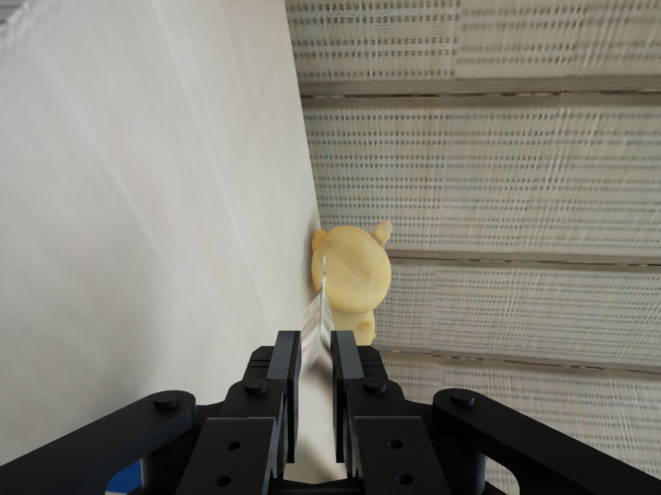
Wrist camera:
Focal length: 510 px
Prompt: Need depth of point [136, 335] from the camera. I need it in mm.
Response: 255 millimeters

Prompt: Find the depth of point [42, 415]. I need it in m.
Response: 0.190 meters

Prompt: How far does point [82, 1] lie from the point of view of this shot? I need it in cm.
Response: 20.4 centimeters

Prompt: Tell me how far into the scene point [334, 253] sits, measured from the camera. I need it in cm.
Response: 68.2 centimeters

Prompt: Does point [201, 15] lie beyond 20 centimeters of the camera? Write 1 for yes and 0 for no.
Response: 1

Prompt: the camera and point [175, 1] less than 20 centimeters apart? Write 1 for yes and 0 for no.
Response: 0

